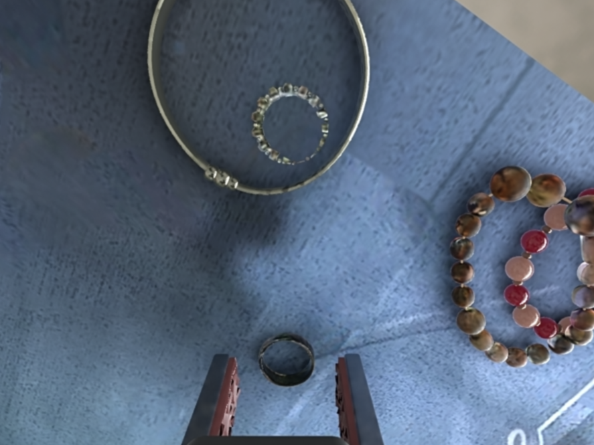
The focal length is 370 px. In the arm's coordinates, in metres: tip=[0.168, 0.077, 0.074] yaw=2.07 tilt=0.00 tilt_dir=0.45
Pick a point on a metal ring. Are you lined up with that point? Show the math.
Metal ring: at (268, 373)
Spot straight below the gripper: (288, 352)
Gap right in the image: about -0.008 m
Gap up in the image: about -0.006 m
Image right, in the arm's axes = (cos(yaw), sin(yaw)) = (cos(2.07), sin(2.07)) = (-0.479, 0.878)
Image up, in the arm's axes = (-sin(yaw), cos(yaw)) = (-0.878, -0.479)
Move = gap right * image right + gap up * image up = -0.008 * (-0.479, 0.878) + (-0.006) * (-0.878, -0.479) = (0.009, -0.004) m
Target = tip + move = (0.168, 0.077) + (0.009, -0.004) = (0.177, 0.073) m
Length of the move = sqrt(0.009^2 + (-0.004)^2) = 0.010 m
Lined up (within 0.02 m)? 0.010 < 0.02, so yes
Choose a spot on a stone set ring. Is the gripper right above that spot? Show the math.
Stone set ring: at (274, 95)
Spot straight below the gripper: (288, 352)
Gap right in the image: about -0.003 m
Gap up in the image: about 0.092 m
Image right, in the arm's axes = (cos(yaw), sin(yaw)) = (cos(2.07), sin(2.07)) = (-0.479, 0.878)
Image up, in the arm's axes = (-sin(yaw), cos(yaw)) = (-0.878, -0.479)
Move = gap right * image right + gap up * image up = -0.003 * (-0.479, 0.878) + 0.092 * (-0.878, -0.479) = (-0.079, -0.047) m
Target = tip + move = (0.168, 0.077) + (-0.079, -0.047) = (0.089, 0.030) m
Length of the move = sqrt((-0.079)^2 + (-0.047)^2) = 0.092 m
Lined up (within 0.02 m)? 0.092 >= 0.02, so no
